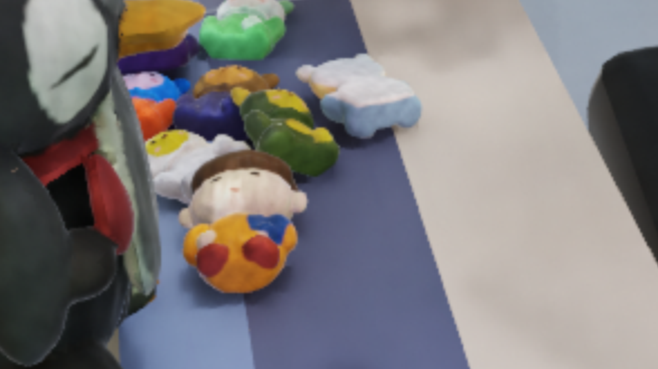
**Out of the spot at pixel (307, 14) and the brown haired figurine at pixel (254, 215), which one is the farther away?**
the spot at pixel (307, 14)

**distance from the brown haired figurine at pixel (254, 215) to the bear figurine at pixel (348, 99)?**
97 mm

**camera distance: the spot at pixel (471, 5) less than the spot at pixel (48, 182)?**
no

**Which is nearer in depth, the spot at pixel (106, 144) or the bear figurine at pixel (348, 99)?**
the spot at pixel (106, 144)

